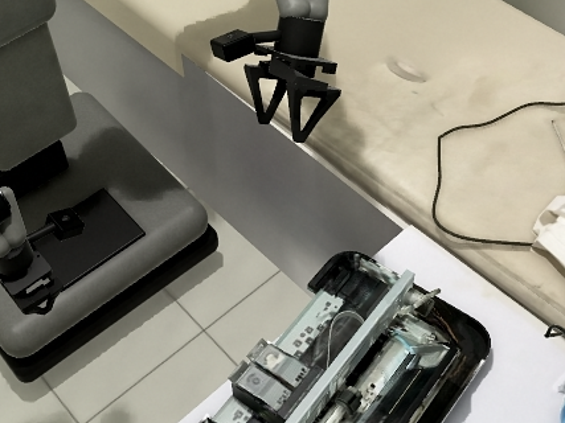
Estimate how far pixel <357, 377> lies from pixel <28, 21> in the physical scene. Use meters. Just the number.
0.70
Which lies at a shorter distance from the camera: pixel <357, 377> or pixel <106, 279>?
pixel <357, 377>
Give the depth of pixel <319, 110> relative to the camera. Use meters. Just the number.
1.05
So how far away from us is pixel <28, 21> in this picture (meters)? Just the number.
1.28
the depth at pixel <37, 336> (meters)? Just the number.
1.60
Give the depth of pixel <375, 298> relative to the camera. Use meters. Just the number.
1.25
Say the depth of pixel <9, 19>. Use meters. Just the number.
1.25
